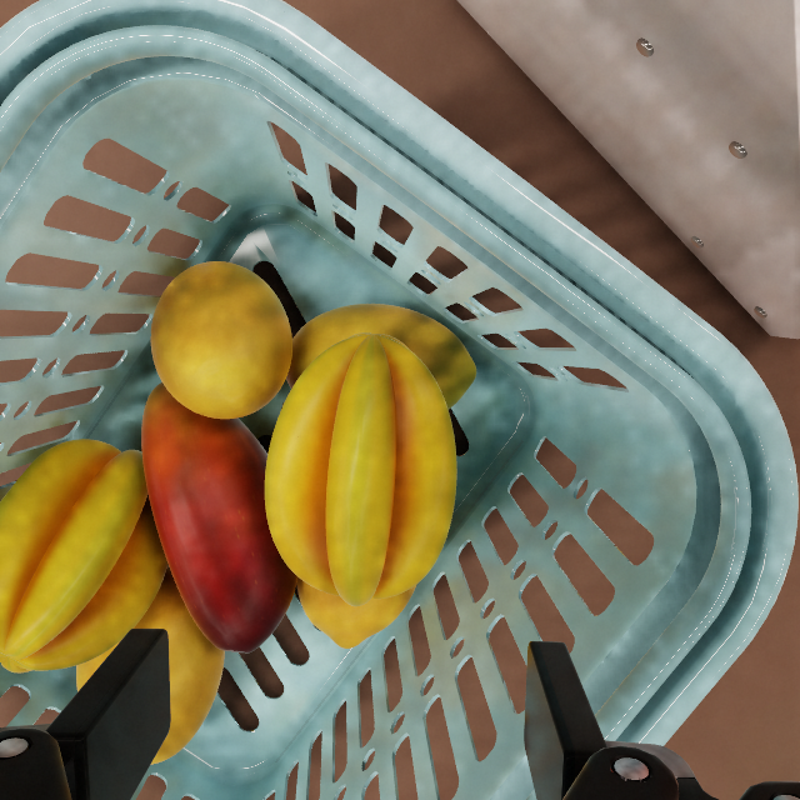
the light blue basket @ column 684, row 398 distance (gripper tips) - 10.1cm
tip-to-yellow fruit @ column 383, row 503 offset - 0.2cm right; 0.1cm up; 11.3cm forward
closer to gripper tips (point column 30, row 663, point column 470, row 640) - point column 470, row 640
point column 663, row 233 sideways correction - 12.8cm right
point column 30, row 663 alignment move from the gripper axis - 13.0cm left; 6.4cm down
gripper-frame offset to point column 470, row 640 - 3.4cm right; 5.7cm down; 12.8cm forward
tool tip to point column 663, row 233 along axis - 22.9cm
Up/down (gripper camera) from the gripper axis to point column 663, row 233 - up
